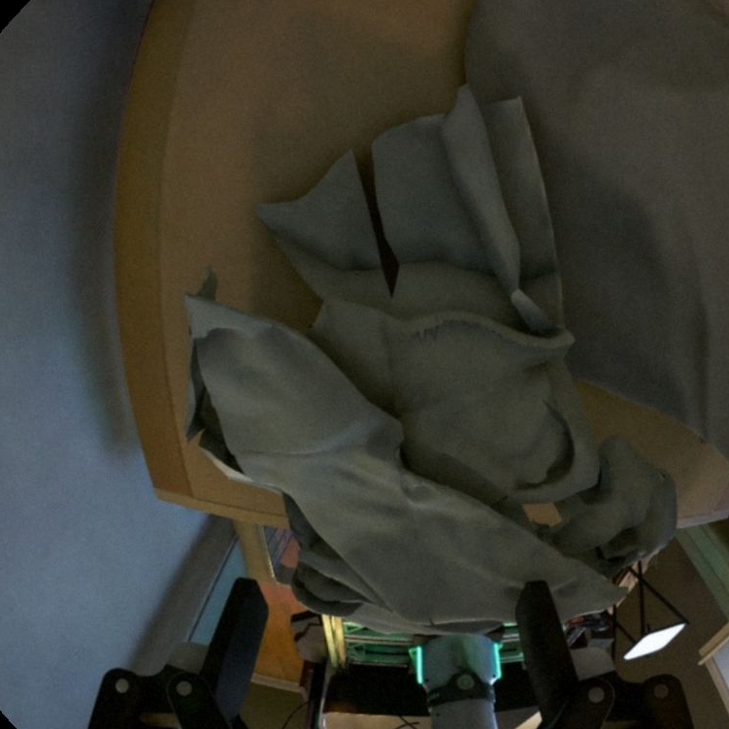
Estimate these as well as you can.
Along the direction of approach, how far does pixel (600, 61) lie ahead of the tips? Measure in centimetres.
Looks like 6.8 centimetres.
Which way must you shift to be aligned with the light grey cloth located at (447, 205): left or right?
Right, as far as I can tell.
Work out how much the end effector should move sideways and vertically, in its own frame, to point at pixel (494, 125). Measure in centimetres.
Shift 4.4 centimetres right and 15.9 centimetres up.
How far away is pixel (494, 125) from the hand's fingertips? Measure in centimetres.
Distance is 18.3 centimetres.
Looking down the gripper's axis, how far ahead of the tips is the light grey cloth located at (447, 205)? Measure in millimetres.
86 millimetres.
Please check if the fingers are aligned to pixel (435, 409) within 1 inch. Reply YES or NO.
NO
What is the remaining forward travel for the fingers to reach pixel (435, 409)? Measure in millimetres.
That'd be 42 millimetres.
